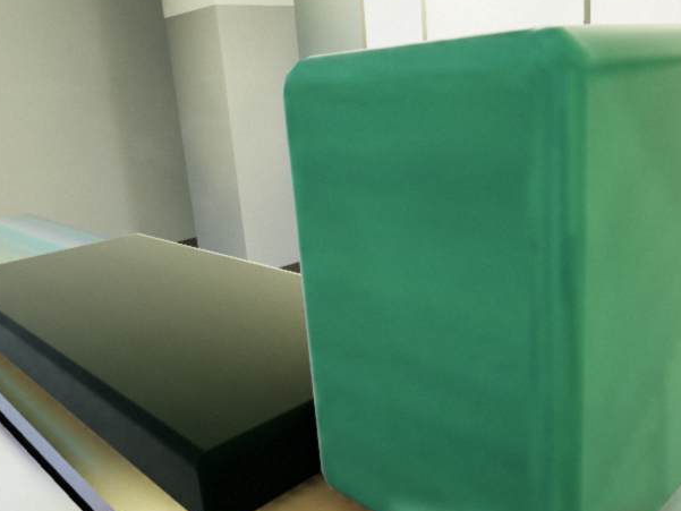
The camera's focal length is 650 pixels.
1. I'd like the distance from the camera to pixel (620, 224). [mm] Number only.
278
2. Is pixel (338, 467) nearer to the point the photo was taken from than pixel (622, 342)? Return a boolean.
false
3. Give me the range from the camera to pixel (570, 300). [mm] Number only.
262
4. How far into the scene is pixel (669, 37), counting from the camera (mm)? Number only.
293
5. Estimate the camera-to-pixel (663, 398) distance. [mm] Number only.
340
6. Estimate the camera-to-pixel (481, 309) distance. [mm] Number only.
285
